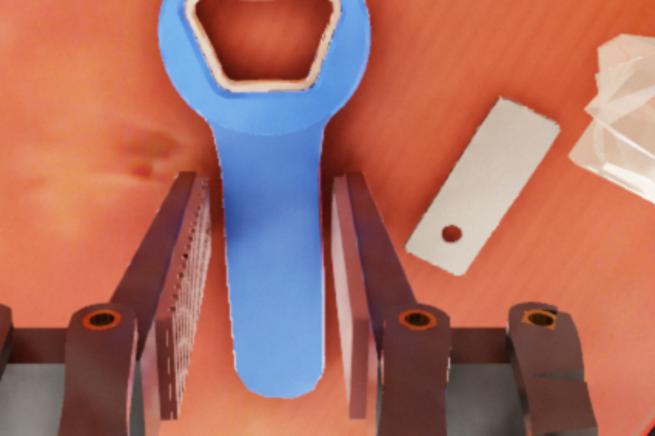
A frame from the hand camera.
Is the small metal plate located at (504, 128) small enough across to fit a 1.7 inches opening?

yes

Whats the length of the small metal plate located at (504, 128)
Report lengths in inches. Spell it out.

two inches

Distance, the blue bottle opener located at (278, 268) to the small metal plate located at (504, 128), in inches? Spell it out.

three inches

